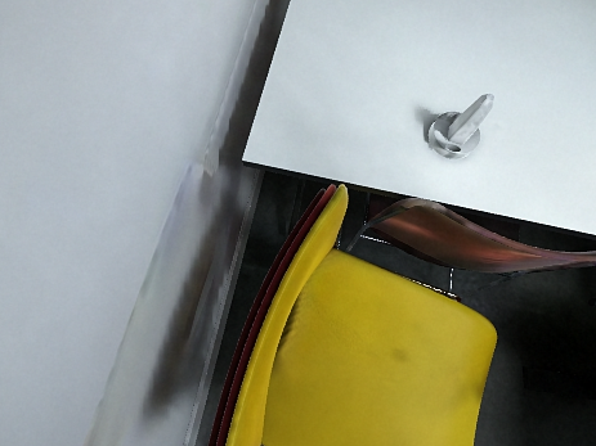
- depth of the yellow chair at (359, 391)
(in centimeters) Digits only.
= 70.5
- Estimate the camera's range to the white holder at (461, 131). (in centimeters) Digits only.
= 56.4
- Depth check: is the point at (569, 282) in front of the reddish-brown chair at (430, 221) from the camera's point of view?
= no
